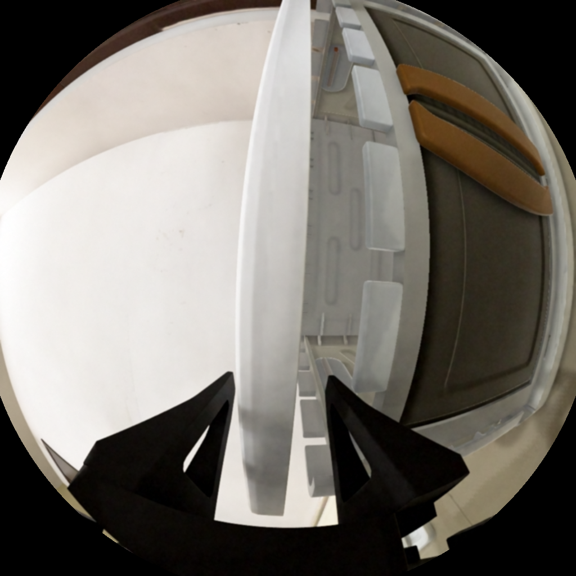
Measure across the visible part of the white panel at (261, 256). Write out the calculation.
Physical span: about 2.1 cm
Edge pixels: (237, 255), (305, 258)
Span in pixels = sqrt((305 - 237)^2 + (258 - 255)^2) = 68 px
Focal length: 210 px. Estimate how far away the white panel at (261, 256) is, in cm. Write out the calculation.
Distance = focal length * physical span / span in pixels = 210 * 2.1 / 68 = 6.5 cm
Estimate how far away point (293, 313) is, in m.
0.062
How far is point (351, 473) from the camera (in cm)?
6.2
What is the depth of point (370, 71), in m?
0.077
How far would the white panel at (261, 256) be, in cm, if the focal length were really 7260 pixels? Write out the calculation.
Distance = focal length * physical span / span in pixels = 7260 * 2.1 / 68 = 224.2 cm
